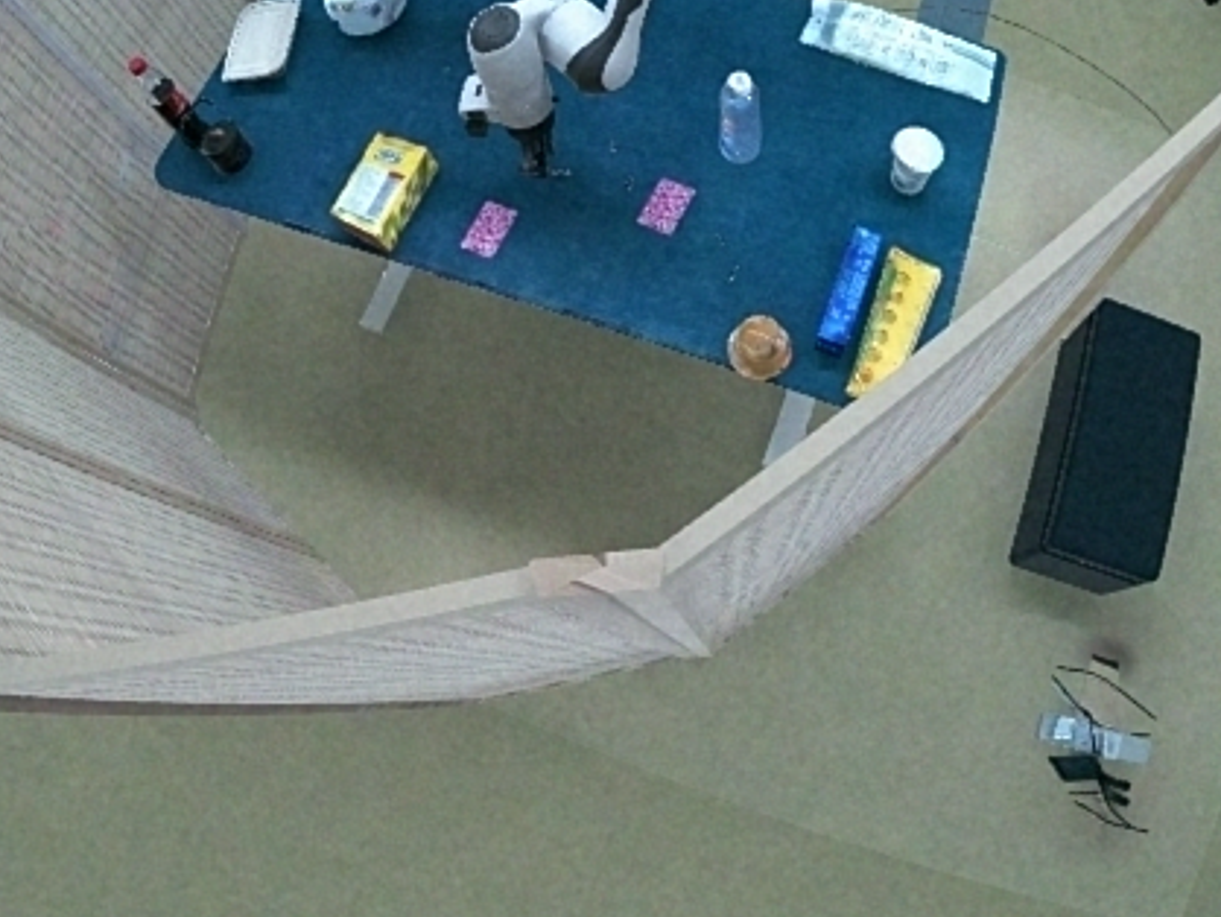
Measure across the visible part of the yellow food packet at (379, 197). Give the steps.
Physical size ≈ 17.2 cm
Edges: (358, 236), (410, 143)
Apparent size = √((410 − 358)² + (236 − 143)²) = 107 px
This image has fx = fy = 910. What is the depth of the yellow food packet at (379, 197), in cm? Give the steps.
Depth = focal length × physical size / apparent size = 910 × 17.2 / 107 = 146.3 cm
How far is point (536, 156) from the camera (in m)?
1.334
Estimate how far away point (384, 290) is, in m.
2.266
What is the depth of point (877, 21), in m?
1.410
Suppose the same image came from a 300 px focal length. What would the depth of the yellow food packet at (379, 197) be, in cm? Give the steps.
Depth = focal length × physical size / apparent size = 300 × 17.2 / 107 = 48.2 cm
